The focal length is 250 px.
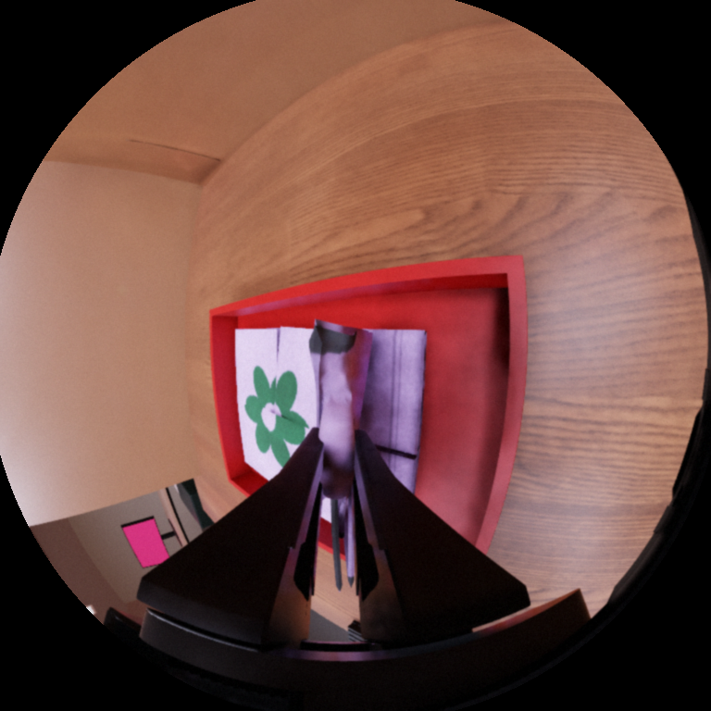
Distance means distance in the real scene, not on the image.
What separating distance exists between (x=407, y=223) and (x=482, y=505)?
198mm

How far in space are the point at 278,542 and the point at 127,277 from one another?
0.521 meters

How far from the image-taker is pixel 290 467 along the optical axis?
61mm

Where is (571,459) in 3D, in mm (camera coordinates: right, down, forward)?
(129, 62, 104)

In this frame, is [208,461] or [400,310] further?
[208,461]

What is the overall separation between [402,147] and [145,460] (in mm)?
640

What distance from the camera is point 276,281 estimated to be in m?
0.241

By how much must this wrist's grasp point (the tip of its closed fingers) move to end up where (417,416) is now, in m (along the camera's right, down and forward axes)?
(0.045, 0.002, 0.055)

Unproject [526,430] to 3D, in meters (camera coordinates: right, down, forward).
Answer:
(0.101, 0.045, 0.122)

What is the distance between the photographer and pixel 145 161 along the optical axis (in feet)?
0.812

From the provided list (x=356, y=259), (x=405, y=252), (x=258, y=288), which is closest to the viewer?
(x=405, y=252)

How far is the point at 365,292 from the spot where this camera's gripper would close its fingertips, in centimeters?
9.7

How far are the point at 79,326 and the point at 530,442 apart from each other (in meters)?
0.602

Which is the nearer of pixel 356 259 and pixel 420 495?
pixel 420 495

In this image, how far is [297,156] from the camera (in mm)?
217

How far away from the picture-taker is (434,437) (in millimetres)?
153

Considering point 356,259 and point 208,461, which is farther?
point 208,461

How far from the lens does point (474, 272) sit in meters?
0.100

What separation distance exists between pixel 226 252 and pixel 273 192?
0.119 m

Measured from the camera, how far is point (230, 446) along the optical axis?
0.273 meters

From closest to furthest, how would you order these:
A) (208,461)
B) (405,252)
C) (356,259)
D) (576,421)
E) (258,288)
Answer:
1. (576,421)
2. (405,252)
3. (356,259)
4. (258,288)
5. (208,461)

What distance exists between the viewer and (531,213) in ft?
0.355

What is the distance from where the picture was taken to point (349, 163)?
17.9 cm

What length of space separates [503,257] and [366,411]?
0.417ft

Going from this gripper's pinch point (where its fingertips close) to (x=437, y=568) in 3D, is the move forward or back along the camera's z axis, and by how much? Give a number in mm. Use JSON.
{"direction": "back", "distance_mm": 66}

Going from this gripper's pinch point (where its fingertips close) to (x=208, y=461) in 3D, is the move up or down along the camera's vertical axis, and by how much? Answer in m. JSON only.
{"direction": "down", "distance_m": 0.176}

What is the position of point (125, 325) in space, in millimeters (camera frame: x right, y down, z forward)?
(-420, -55, 327)
